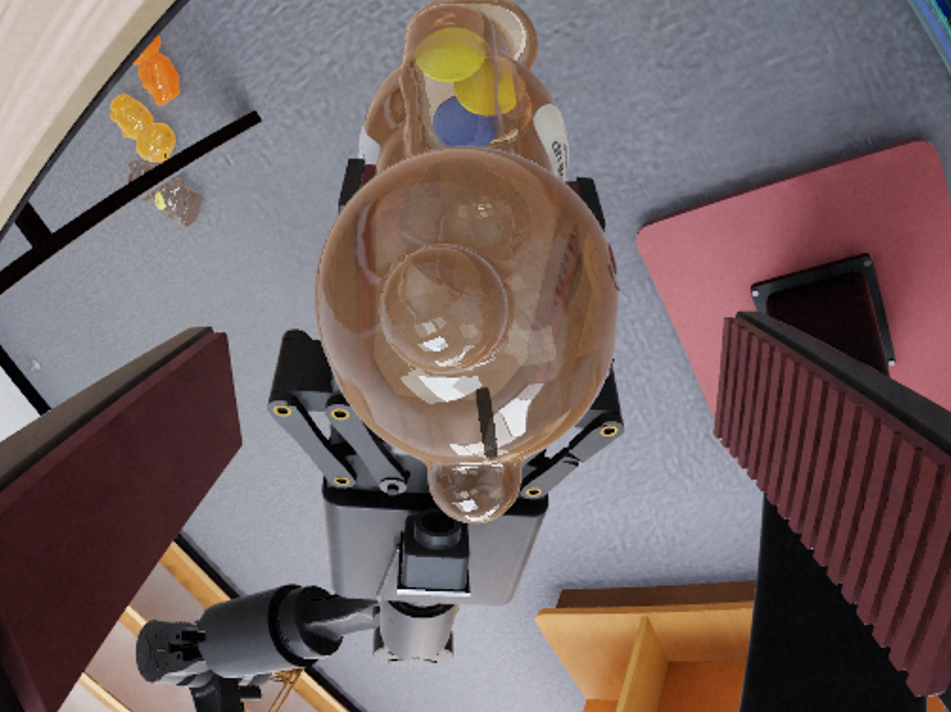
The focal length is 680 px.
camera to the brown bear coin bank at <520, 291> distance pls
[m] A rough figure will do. 0.12 m.
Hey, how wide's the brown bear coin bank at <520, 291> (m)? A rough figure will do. 0.06 m.
